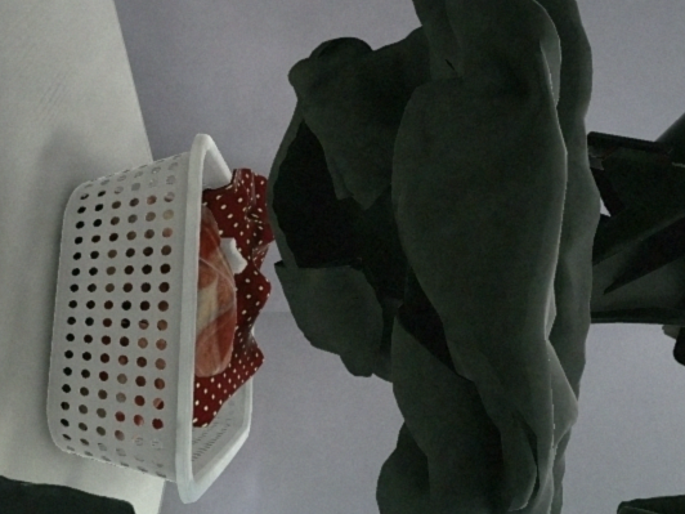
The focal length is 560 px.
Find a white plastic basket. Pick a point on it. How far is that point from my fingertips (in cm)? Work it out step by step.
Where the fingertips would meet: pixel (375, 484), depth: about 9.7 cm
White plastic basket: pixel (174, 443), depth: about 37.0 cm
Forward = object depth - fingertip depth = 37.0 - 9.7 = 27.3 cm
Right of the fingertips: about -12.6 cm
Down from the fingertips: about 9.6 cm
Total distance = sqrt(forward^2 + right^2 + down^2) = sqrt(27.3^2 + (-12.6)^2 + 9.6^2) = 31.6 cm
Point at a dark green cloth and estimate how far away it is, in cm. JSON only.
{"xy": [413, 278], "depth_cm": 14.3}
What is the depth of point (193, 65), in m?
0.621
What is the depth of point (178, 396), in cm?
36.4
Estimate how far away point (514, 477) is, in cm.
10.9
